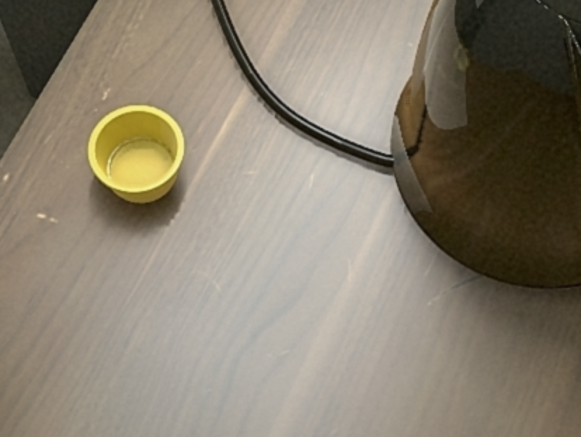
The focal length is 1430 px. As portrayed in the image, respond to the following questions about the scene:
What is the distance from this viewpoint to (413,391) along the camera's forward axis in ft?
2.587

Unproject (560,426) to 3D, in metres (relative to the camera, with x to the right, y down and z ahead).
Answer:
(0.147, 0.113, 0.779)

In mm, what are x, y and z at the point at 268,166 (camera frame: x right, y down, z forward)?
(-13, -31, 842)

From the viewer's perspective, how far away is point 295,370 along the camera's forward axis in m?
0.794

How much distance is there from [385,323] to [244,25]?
20.9 centimetres

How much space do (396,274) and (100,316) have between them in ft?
0.554

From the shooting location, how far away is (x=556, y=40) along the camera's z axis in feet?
2.085

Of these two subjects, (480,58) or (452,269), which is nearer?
(480,58)

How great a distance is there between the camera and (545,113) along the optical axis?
0.662 meters

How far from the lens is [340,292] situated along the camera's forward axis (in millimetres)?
811

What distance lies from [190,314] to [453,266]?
0.152m

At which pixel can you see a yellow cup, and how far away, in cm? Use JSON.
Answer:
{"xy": [142, 169], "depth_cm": 83.9}

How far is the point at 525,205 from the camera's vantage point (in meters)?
0.729

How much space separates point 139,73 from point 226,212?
0.349 feet

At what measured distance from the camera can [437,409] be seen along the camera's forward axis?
0.784 meters

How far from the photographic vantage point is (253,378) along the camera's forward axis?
793 mm

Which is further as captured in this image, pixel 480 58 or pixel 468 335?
pixel 468 335
